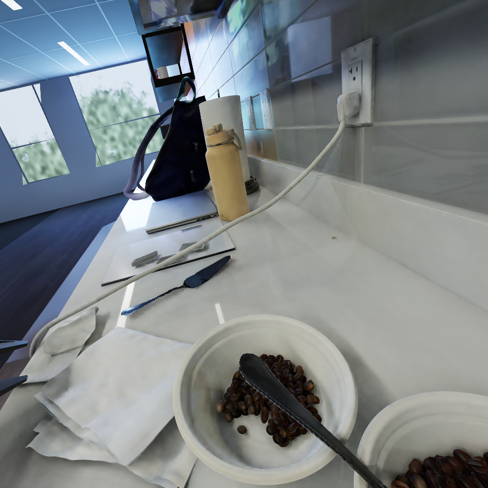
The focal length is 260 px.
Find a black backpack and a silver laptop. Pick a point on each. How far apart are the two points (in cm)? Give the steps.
Black backpack: pixel (180, 163), depth ≈ 105.1 cm
Silver laptop: pixel (181, 215), depth ≈ 84.4 cm
Difference in the image plane ≈ 23.2 cm
Depth difference = 105.1 − 84.4 = 20.7 cm
Total distance = √(difference in the image plane² + depth difference²) = √(23.2² + 20.7²) = 31.1 cm
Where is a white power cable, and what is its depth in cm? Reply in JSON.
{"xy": [225, 227], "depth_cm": 45.8}
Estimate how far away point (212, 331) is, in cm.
28.8
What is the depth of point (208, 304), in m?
0.426
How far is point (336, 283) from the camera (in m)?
0.405
